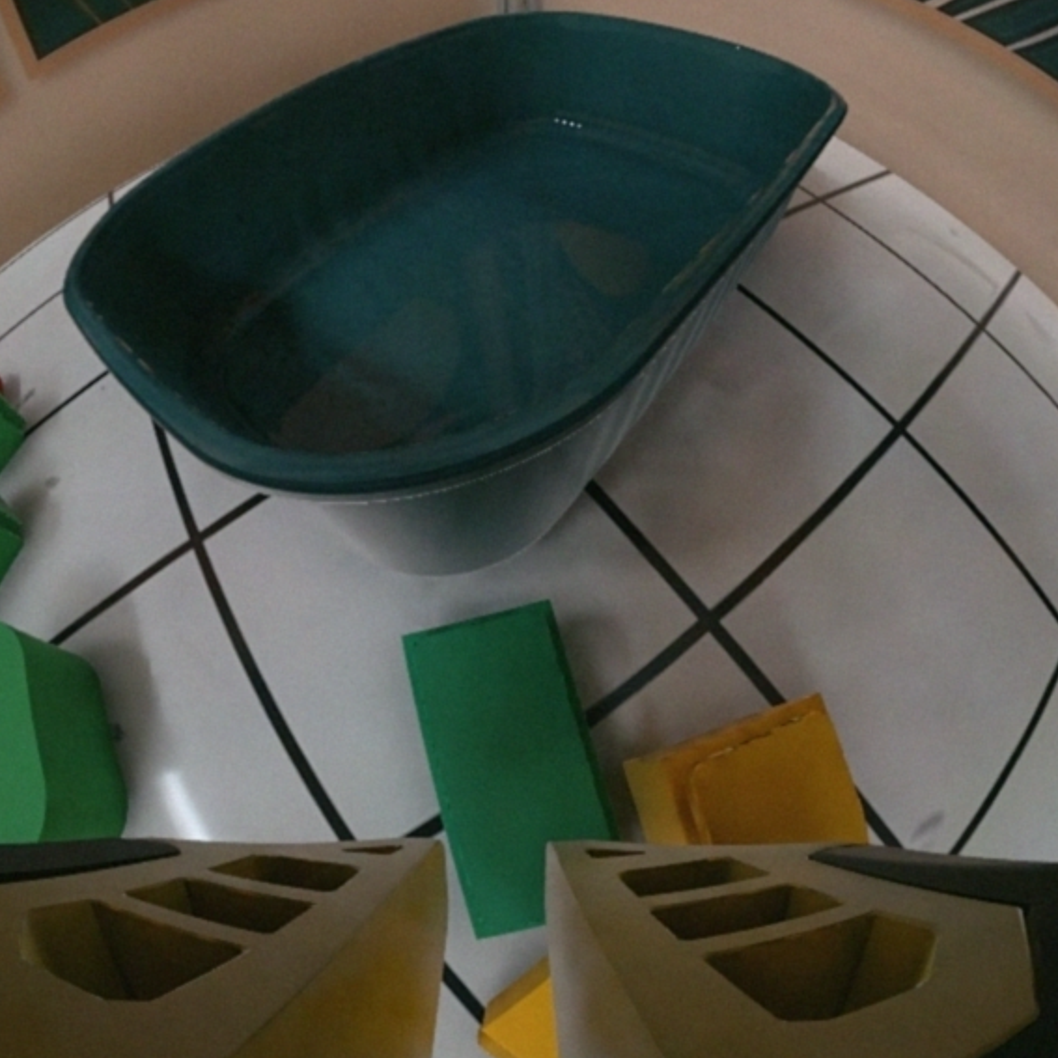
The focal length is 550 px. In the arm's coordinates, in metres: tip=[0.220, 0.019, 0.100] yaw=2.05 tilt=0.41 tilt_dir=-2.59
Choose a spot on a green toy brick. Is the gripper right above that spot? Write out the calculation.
Green toy brick: pixel (521, 689)
Spot straight below the gripper: (504, 849)
Gap right in the picture ≈ 0.003 m
Gap up in the picture ≈ 0.030 m
Picture right, in the arm's axes = (cos(yaw), sin(yaw)) = (cos(2.05), sin(2.05)) = (-0.461, 0.887)
Picture up, in the arm's axes = (-sin(yaw), cos(yaw)) = (-0.887, -0.461)
Move = gap right * picture right + gap up * picture up = 0.003 * (-0.461, 0.887) + 0.030 * (-0.887, -0.461) = (-0.028, -0.011) m
Target = tip + move = (0.220, 0.019) + (-0.028, -0.011) = (0.192, 0.008) m
Length of the move = sqrt((-0.028)^2 + (-0.011)^2) = 0.030 m
Lined up (within 0.02 m)? 0.030 >= 0.02, so no
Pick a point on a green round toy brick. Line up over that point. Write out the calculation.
Green round toy brick: pixel (15, 762)
Spot straight below the gripper: (504, 849)
Gap right in the picture ≈ -0.113 m
Gap up in the picture ≈ 0.000 m
Picture right, in the arm's axes = (cos(yaw), sin(yaw)) = (cos(2.05), sin(2.05)) = (-0.461, 0.887)
Picture up, in the arm's axes = (-sin(yaw), cos(yaw)) = (-0.887, -0.461)
Move = gap right * picture right + gap up * picture up = -0.113 * (-0.461, 0.887) + 0.000 * (-0.887, -0.461) = (0.052, -0.100) m
Target = tip + move = (0.220, 0.019) + (0.052, -0.100) = (0.272, -0.081) m
Length of the move = sqrt(0.052^2 + (-0.100)^2) = 0.113 m
Lined up before moving (within 0.02 m)? 0.113 >= 0.02, so no
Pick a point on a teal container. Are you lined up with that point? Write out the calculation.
Teal container: pixel (381, 372)
Spot straight below the gripper: (504, 849)
Gap right in the picture ≈ -0.037 m
Gap up in the picture ≈ 0.123 m
Picture right, in the arm's axes = (cos(yaw), sin(yaw)) = (cos(2.05), sin(2.05)) = (-0.461, 0.887)
Picture up, in the arm's axes = (-sin(yaw), cos(yaw)) = (-0.887, -0.461)
Move = gap right * picture right + gap up * picture up = -0.037 * (-0.461, 0.887) + 0.123 * (-0.887, -0.461) = (-0.092, -0.090) m
Target = tip + move = (0.220, 0.019) + (-0.092, -0.090) = (0.128, -0.071) m
Length of the move = sqrt((-0.092)^2 + (-0.090)^2) = 0.129 m
Lined up (within 0.02 m)? 0.129 >= 0.02, so no
